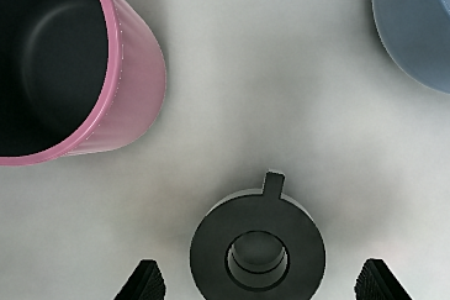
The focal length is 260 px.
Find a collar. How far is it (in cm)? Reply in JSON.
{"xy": [211, 274], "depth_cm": 12.8}
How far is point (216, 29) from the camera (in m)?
0.137
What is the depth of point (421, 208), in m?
0.150
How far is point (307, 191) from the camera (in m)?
0.149
